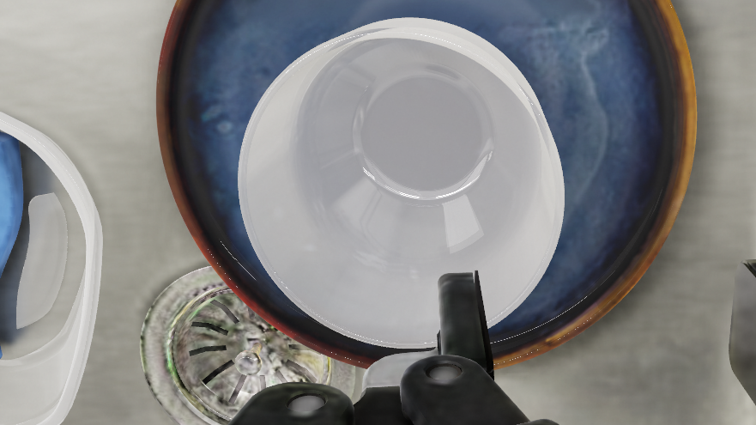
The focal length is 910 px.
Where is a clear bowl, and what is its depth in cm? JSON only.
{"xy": [390, 105], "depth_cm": 38.1}
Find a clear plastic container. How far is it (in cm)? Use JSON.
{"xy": [51, 379], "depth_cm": 44.2}
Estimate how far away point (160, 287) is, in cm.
44.9
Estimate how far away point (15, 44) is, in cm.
39.9
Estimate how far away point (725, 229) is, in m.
0.402
